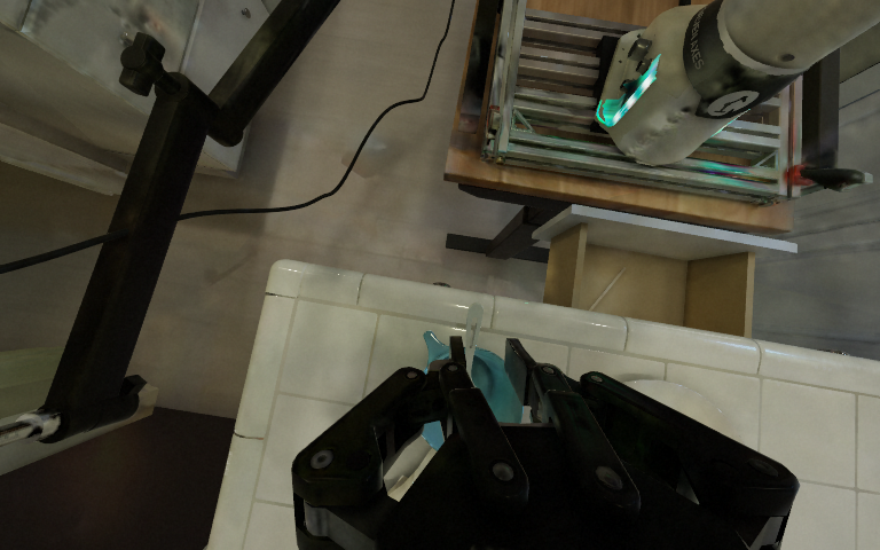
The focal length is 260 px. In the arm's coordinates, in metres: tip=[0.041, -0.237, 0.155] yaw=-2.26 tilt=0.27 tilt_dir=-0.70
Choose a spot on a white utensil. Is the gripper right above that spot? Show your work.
White utensil: pixel (476, 307)
Where the gripper would land: (470, 338)
Gap right in the image ≈ 0.002 m
Gap up in the image ≈ 0.026 m
Image right, in the arm's axes = (cos(yaw), sin(yaw)) = (cos(-2.26), sin(-2.26)) = (-0.636, -0.772)
Image up, in the arm's axes = (-sin(yaw), cos(yaw)) = (0.772, -0.636)
Move = gap right * image right + gap up * image up = 0.002 * (-0.636, -0.772) + 0.026 * (0.772, -0.636) = (0.019, -0.018) m
Goal = tip + move = (0.041, -0.237) + (0.019, -0.018) = (0.060, -0.255) m
Distance to move = sqrt(0.019^2 + (-0.018)^2) = 0.026 m
Lined up (within 0.02 m)? 0.026 >= 0.02, so no
